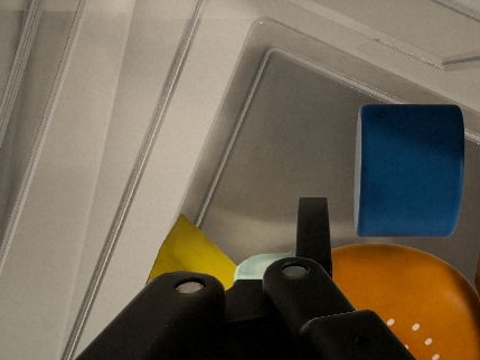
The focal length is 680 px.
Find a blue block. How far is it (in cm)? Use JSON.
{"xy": [396, 182], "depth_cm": 19.1}
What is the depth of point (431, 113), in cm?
19.2
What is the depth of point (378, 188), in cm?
19.2
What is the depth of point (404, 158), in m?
0.190
